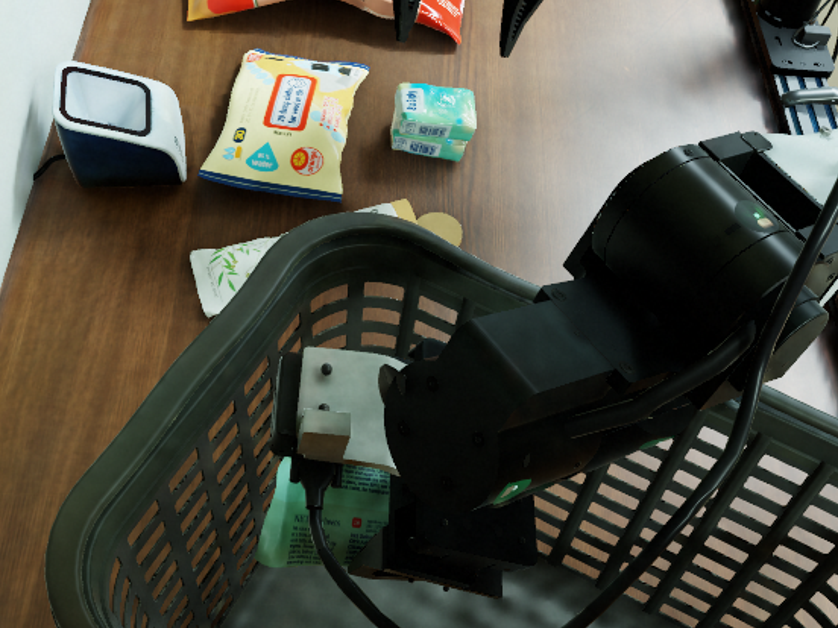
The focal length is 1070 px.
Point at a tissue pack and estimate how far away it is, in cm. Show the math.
Location: (421, 106)
Endpoints: (394, 107), (474, 115)
Size in the image = sqrt((474 - 394)^2 + (115 - 107)^2) = 80 px
Real size: about 7.7 cm
Distance from the camera = focal length * real size / size in the image = 1070 * 7.7 / 80 = 103.0 cm
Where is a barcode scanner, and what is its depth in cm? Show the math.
Location: (149, 146)
Endpoints: (54, 120), (185, 146)
Size in the image = sqrt((185 - 54)^2 + (146 - 120)^2) = 134 px
Real size: about 12.4 cm
Distance from the camera = focal length * real size / size in the image = 1070 * 12.4 / 134 = 99.0 cm
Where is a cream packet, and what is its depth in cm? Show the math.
Location: (283, 149)
Endpoints: (227, 110), (345, 135)
Size in the image = sqrt((345 - 227)^2 + (135 - 110)^2) = 121 px
Real size: about 11.7 cm
Distance from the camera = focal length * real size / size in the image = 1070 * 11.7 / 121 = 103.5 cm
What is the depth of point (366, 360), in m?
0.481
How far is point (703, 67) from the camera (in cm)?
118.2
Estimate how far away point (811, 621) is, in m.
0.791
